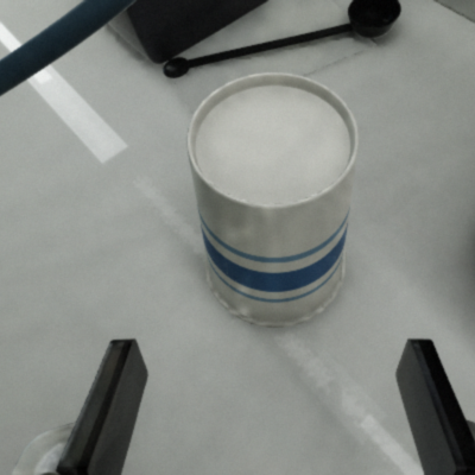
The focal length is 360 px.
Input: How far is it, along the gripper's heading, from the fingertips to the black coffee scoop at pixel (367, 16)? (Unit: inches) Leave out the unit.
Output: 11.1
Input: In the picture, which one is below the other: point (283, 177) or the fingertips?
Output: the fingertips
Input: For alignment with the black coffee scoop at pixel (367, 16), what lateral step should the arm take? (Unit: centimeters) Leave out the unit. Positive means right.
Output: +8.3
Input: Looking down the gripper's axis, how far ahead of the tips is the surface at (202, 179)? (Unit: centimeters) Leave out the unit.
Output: 2.2
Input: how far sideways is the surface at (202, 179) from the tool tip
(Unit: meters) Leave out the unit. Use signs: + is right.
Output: -0.023
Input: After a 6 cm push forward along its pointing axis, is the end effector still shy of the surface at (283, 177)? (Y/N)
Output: N
